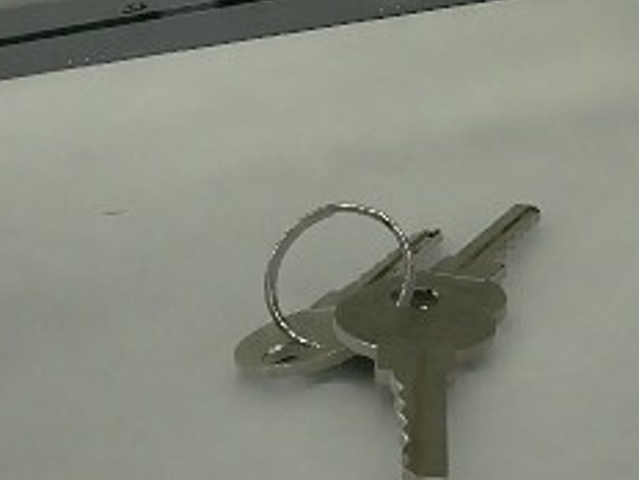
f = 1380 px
In camera coordinates, point 348,208 has a depth of 180 millimetres.
The z-distance from the camera to point 207,73 is 374 millimetres.
Between point 296,75 and point 491,412, the one that lies farther from the camera is point 296,75.
From the camera's viewpoint, the farther of point 119,125 and point 274,136 is point 119,125.
The camera sees point 420,40 at a depth of 349 millimetres.
